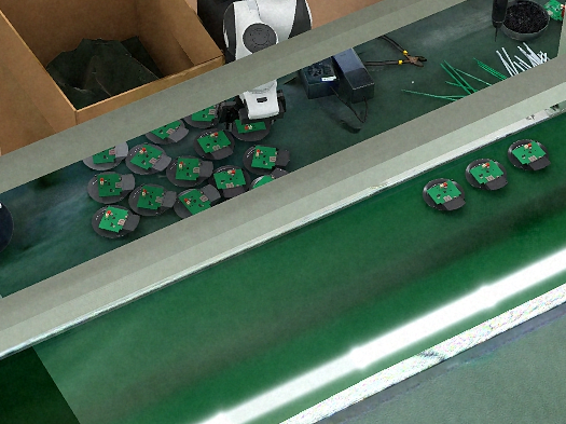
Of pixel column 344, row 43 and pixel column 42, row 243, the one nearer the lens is pixel column 344, row 43.
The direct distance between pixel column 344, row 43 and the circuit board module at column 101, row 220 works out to 1.21 m.
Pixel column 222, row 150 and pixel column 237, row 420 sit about 0.68 m from each other.
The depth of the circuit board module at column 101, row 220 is 4.00 m.
